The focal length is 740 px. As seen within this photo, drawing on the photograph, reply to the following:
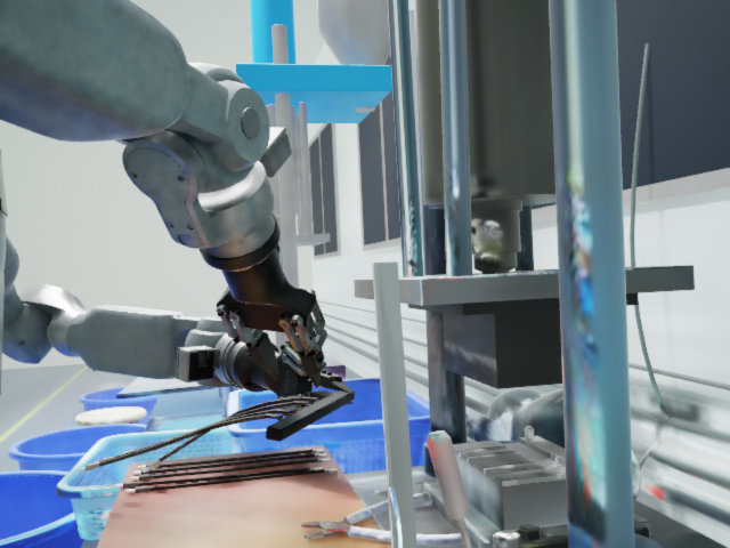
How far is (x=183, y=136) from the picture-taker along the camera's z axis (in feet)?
1.644

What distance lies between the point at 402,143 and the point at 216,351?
15.80 inches

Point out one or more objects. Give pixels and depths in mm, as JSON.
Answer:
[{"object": "black bar", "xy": [277, 428], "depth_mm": 657}, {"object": "metal bar", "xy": [390, 279], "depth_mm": 516}, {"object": "black wire", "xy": [201, 483], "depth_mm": 868}, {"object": "dark grey wire", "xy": [152, 448], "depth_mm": 756}]

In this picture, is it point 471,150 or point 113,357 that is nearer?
point 471,150

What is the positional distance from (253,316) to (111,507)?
525 mm

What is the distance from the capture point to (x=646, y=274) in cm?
60.5

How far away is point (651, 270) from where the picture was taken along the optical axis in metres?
0.607

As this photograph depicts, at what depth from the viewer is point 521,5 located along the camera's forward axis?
0.647m

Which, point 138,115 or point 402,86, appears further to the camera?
point 402,86

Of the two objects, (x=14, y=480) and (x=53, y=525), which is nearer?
(x=53, y=525)

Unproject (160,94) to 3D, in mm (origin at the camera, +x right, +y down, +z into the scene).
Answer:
(-122, -107, 442)

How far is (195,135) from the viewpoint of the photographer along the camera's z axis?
0.496 meters

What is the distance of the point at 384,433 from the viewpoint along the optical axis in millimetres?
508

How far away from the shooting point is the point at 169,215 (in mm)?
536

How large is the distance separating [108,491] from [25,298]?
1.175 ft

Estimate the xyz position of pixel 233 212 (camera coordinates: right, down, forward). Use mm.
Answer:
(-100, -46, 559)

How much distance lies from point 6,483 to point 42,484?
82 millimetres

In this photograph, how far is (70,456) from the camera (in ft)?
7.307
